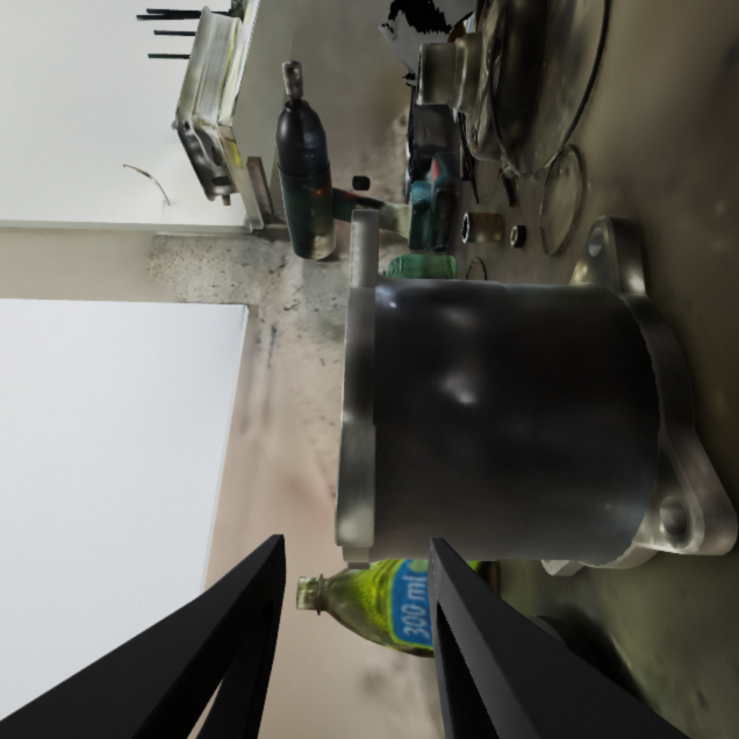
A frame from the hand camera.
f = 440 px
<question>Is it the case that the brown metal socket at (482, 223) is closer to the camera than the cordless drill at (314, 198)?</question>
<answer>Yes.</answer>
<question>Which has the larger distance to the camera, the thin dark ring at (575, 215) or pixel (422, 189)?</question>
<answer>Pixel (422, 189).</answer>
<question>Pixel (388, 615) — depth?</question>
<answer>Around 31.8 cm.</answer>
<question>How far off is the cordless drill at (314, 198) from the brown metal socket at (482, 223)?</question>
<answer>Around 25.9 cm.</answer>
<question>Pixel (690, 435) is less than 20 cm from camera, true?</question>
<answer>Yes.</answer>
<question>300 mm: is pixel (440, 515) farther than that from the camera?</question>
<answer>No.</answer>
